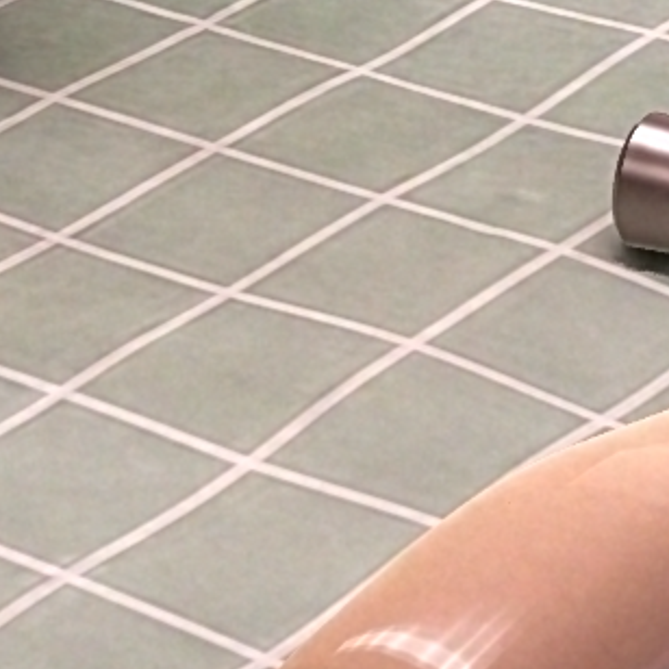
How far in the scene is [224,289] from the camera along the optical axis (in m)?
0.722

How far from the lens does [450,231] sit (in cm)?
74.2

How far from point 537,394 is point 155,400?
0.207 ft

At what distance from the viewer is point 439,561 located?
0.505 meters

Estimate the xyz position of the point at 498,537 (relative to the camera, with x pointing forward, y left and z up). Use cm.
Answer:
(50.8, -2.0, -2.5)

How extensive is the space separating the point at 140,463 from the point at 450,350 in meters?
0.063

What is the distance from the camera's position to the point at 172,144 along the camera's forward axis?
776mm

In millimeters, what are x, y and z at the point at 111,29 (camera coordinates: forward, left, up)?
(826, 44, 61)

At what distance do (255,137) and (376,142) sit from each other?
2.3 cm

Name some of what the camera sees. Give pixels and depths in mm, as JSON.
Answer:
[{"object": "squeeze bottle", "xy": [637, 559], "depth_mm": 510}]

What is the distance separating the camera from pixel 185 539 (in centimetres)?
64.6

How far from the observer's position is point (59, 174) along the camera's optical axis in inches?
30.07

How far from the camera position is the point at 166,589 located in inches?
24.82

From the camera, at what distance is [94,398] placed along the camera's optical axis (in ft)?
2.247
